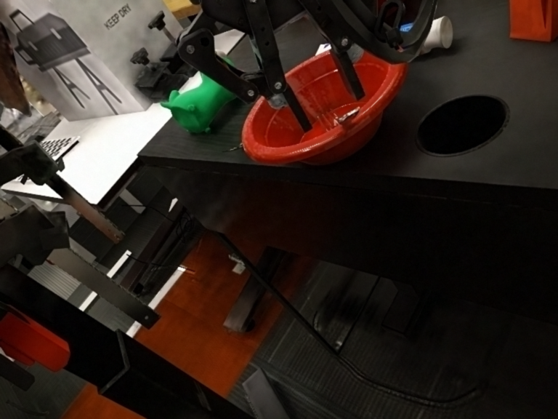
camera to the black table clamp located at (x=162, y=85) distance pls
Answer:
114 cm
How much distance separates the camera from the green toy located at (x=213, y=97)?
Answer:
61 cm
Relative to the camera, is the spot at (x=193, y=161) nearer than the fork located at (x=341, y=121)?
Answer:
No
Depth ordering question: the spot at (x=450, y=79) in front of the spot at (x=243, y=110) relative to the camera?
Answer:
Yes
Compute the depth of the spot at (x=91, y=36) in camera coordinates.
Answer:
105 cm
Along the viewing direction, how far away is the spot at (x=152, y=320)?
Answer:
44 cm
Any idea how far the black table clamp located at (x=162, y=85) is from the spot at (x=243, y=110)?
Answer:
61 cm
